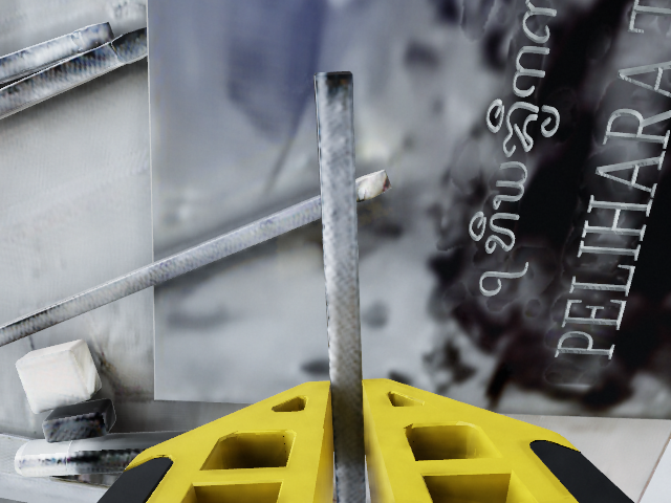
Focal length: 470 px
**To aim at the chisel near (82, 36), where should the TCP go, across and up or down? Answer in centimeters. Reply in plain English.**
Needs 7.7 cm left and 6.3 cm up to point at the chisel near (82, 36).

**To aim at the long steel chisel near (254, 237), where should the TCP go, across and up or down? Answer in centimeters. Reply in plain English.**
Needs 2.5 cm left and 1.0 cm up to point at the long steel chisel near (254, 237).

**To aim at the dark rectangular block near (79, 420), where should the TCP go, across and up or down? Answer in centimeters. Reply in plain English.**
Needs 9.3 cm left and 6.2 cm down to point at the dark rectangular block near (79, 420).

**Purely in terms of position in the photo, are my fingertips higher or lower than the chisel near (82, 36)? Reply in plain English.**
In the photo, the fingertips appear lower than the chisel near (82, 36).

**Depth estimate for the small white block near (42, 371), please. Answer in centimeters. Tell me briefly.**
Looks like 16.5 cm.

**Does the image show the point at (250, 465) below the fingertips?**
Yes.

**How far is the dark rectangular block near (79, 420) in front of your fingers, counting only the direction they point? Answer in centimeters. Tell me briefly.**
Close to 5.5 cm.

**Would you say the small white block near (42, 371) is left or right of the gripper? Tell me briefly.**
Should be left.

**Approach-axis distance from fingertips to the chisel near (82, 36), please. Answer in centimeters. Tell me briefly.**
8.7 cm or so.

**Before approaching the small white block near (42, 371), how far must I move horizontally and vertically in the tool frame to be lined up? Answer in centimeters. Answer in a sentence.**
The in-plane displacement from the gripper axis to the small white block near (42, 371) amounts to 10.4 cm left and 4.3 cm down.

